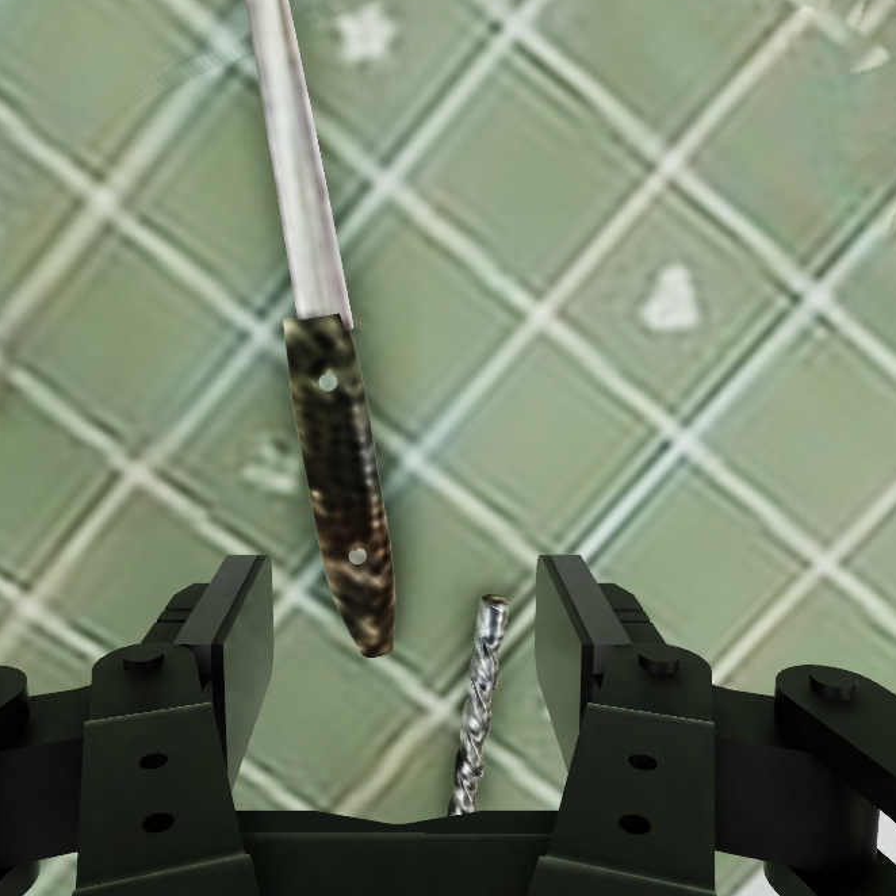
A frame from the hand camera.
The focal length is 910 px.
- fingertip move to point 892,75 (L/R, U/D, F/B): right: 11.7 cm; up: 10.1 cm; forward: 8.5 cm
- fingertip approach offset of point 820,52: 8.4 cm
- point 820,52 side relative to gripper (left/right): right
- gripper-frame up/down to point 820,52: up: 10.6 cm
